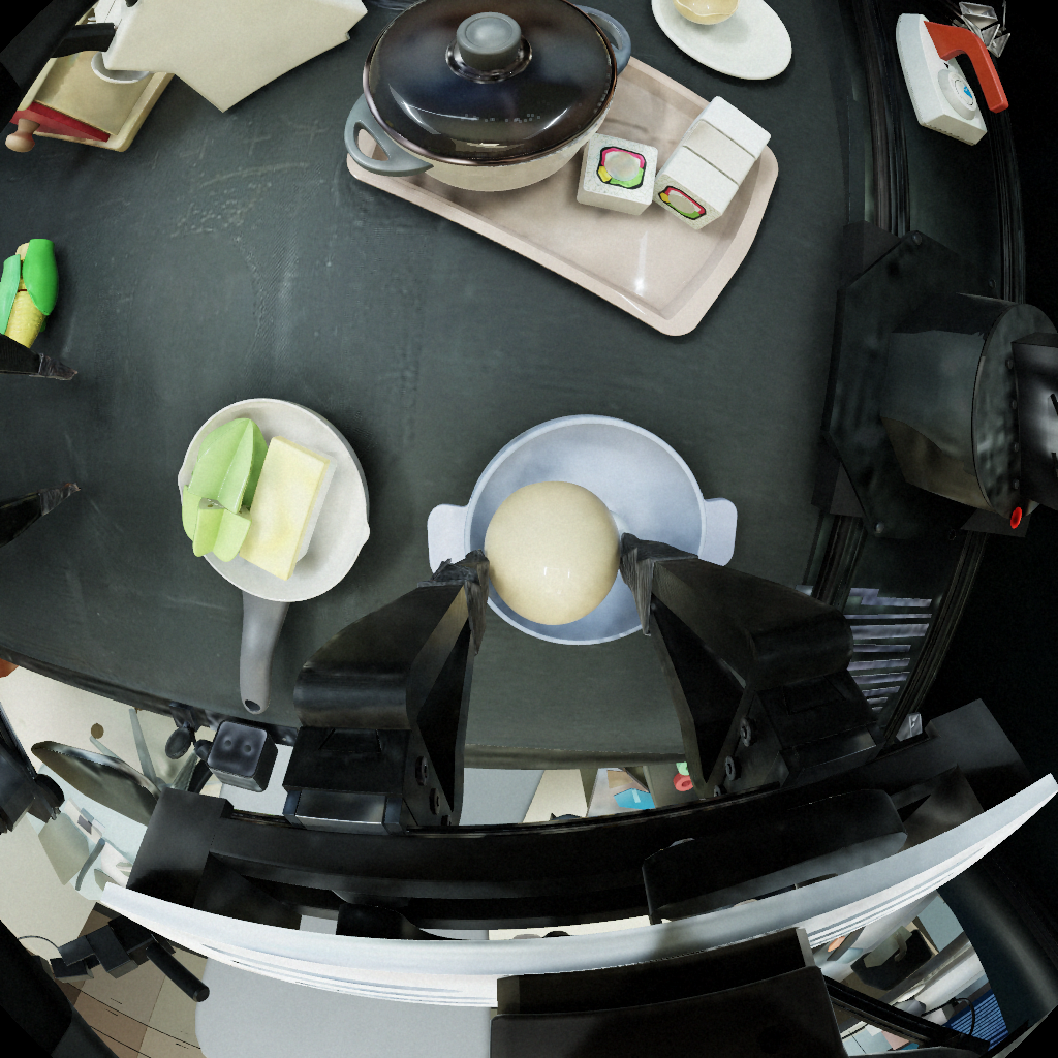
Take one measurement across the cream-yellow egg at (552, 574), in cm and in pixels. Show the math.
True size ≈ 4.2 cm
Edges: (552, 481), (552, 625)
Apparent size = 625 − 481 = 144 px
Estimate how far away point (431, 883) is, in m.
0.053
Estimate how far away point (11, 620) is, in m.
0.286
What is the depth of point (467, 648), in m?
0.123
